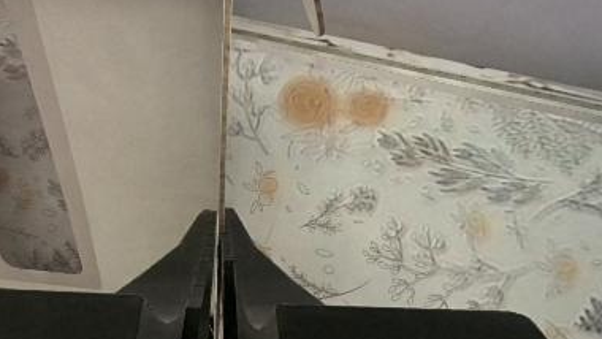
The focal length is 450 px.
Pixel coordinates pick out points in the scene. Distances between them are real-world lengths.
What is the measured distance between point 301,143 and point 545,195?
0.162 m

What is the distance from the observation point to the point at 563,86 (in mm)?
375

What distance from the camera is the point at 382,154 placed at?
334mm

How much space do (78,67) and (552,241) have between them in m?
0.313

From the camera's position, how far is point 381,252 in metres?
0.321

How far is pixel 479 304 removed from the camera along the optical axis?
1.061 feet

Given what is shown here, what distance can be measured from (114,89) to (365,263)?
21.8 cm

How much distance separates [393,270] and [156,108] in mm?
217

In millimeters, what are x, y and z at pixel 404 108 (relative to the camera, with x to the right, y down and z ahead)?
(68, -43, 343)

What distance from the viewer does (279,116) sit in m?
0.330

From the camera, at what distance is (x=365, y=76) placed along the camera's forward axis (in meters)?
0.344

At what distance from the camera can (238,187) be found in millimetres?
317

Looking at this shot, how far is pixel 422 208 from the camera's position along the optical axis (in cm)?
33.1

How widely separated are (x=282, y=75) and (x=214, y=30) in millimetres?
200

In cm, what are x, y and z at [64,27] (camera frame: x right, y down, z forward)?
(-7.7, -4.7, 13.4)

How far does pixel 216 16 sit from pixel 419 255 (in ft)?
0.778

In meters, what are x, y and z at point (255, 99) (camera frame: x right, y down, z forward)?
(-0.035, -0.052, 0.330)

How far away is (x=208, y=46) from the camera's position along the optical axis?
5.58 inches
